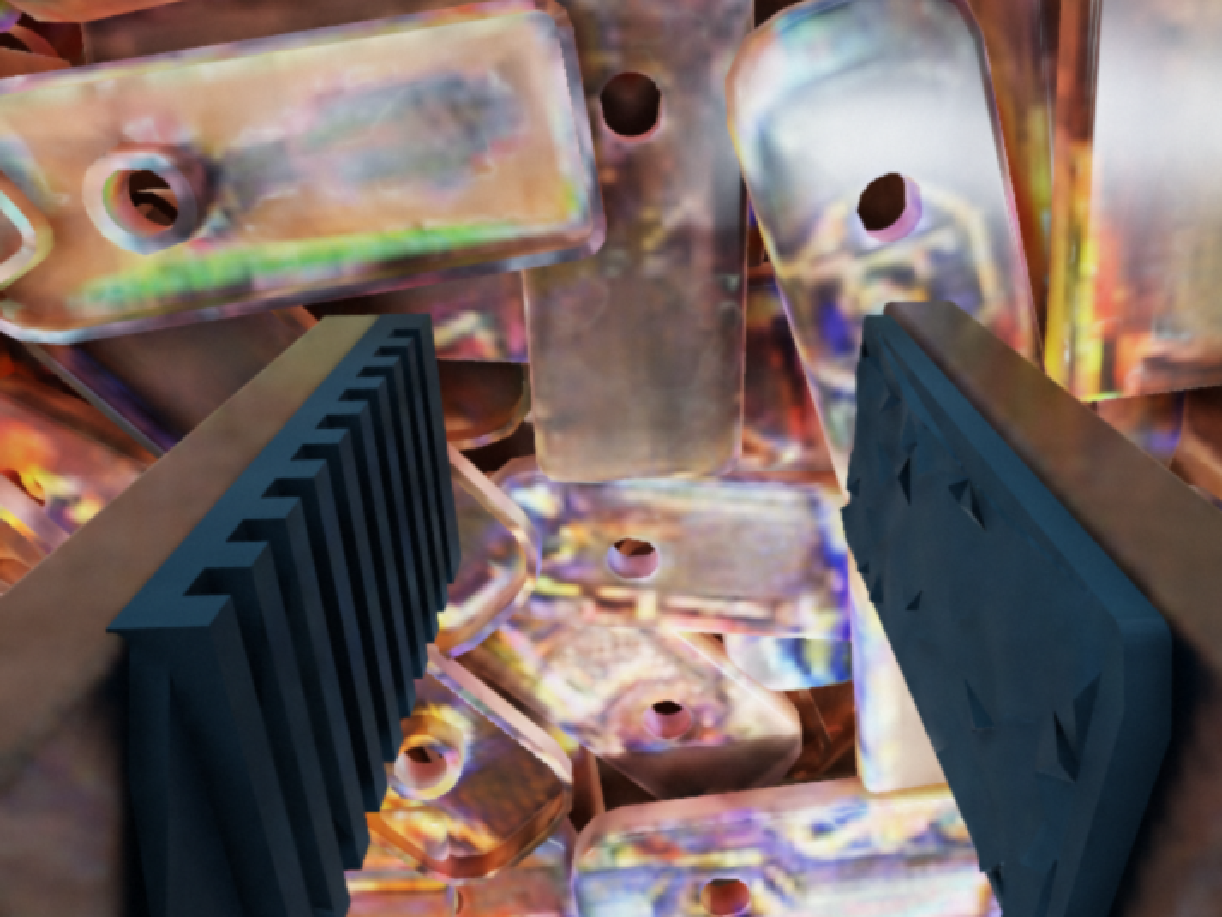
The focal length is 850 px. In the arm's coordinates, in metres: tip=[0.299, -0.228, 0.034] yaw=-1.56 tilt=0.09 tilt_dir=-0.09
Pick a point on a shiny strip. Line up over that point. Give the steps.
Shiny strip: pixel (847, 863)
Spot straight below the gripper: (640, 373)
Gap right in the picture ≈ 0.024 m
Gap up in the picture ≈ -0.066 m
Picture right, in the arm's axes = (cos(yaw), sin(yaw)) = (cos(-1.56), sin(-1.56)) = (0.011, -1.000)
Picture up, in the arm's axes = (-sin(yaw), cos(yaw)) = (1.000, 0.011)
Move = gap right × picture right + gap up × picture up = 0.024 × (0.011, -1.000) + (-0.066) × (1.000, 0.011) = (-0.066, -0.025) m
Goal = tip + move = (0.299, -0.228) + (-0.066, -0.025) = (0.233, -0.253) m
Length of the move = √((-0.066)² + (-0.025)²) = 0.071 m
Already lined up (within 0.02 m)? 0.071 ≥ 0.02, so no
